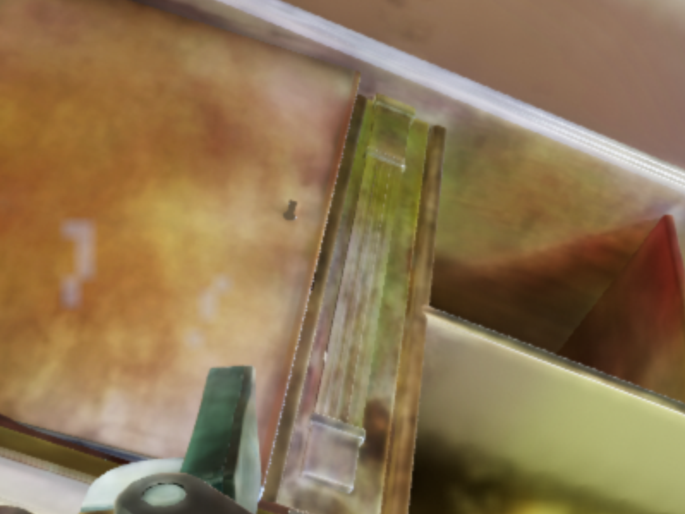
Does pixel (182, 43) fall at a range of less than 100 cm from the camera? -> yes
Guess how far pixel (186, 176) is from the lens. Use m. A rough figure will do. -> 0.35 m
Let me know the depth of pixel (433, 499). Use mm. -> 408 mm
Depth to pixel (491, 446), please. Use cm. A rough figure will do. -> 38 cm
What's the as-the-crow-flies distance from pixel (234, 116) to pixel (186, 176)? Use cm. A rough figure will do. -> 4 cm
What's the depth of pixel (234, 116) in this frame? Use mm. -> 383 mm
